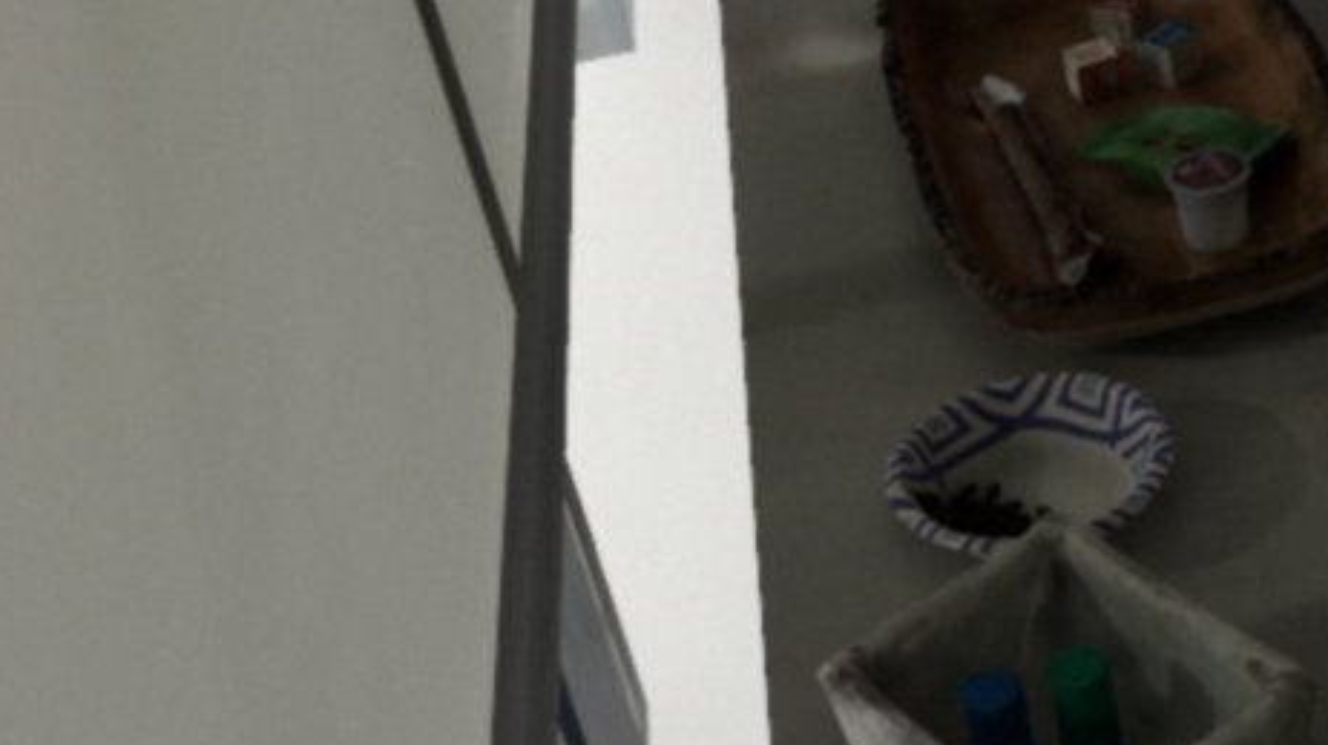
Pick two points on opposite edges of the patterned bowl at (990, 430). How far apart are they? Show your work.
True size ≈ 15.1 cm
Opposite edges: (885, 489), (1172, 438)
Apparent size = √((1172 − 885)² + (489 − 438)²) = 291 px
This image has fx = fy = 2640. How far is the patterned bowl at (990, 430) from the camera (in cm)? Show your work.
Depth = focal length × true size / apparent size = 2640 × 15.1 / 291 = 137.0 cm
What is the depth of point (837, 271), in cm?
161.8
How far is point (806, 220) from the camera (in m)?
1.673
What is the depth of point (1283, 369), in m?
1.458
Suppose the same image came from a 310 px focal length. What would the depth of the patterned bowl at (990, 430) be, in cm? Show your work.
Depth = focal length × true size / apparent size = 310 × 15.1 / 291 = 16.1 cm
